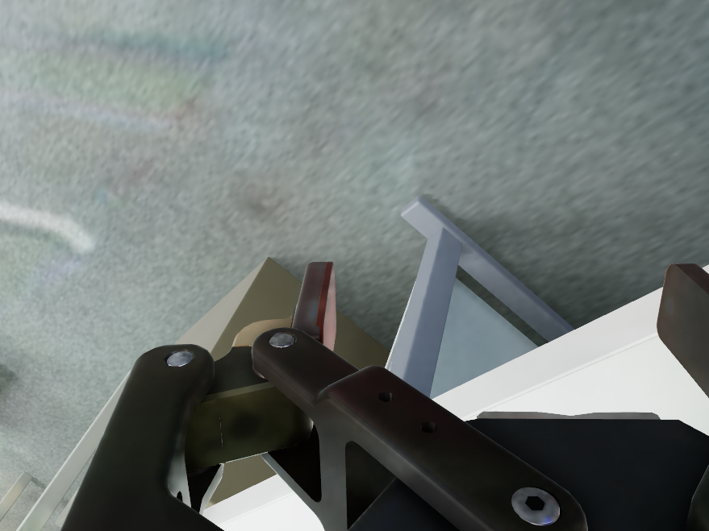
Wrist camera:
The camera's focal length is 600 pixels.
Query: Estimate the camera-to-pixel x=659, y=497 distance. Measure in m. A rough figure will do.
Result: Around 0.08 m.
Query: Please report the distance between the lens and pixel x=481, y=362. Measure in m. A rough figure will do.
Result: 1.32 m from the camera.
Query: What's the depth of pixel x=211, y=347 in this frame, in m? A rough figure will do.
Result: Around 1.32 m.
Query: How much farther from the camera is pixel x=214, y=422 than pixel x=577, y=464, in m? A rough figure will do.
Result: About 0.02 m.
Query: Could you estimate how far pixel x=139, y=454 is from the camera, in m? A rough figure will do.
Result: Maybe 0.09 m.
